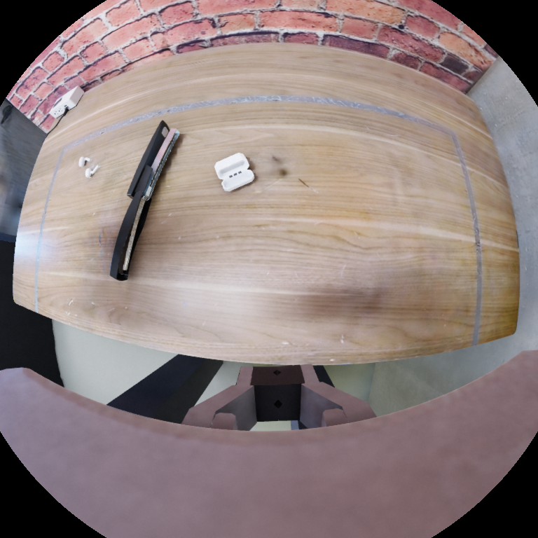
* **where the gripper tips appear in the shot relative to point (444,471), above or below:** above
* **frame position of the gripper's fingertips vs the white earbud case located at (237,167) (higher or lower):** lower
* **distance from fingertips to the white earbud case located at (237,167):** 308 millimetres
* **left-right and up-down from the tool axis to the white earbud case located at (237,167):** left 55 millimetres; up 193 millimetres
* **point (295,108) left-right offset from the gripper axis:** right 44 millimetres
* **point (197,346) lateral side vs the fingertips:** left
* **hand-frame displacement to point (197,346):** left 115 millimetres; down 83 millimetres; forward 217 millimetres
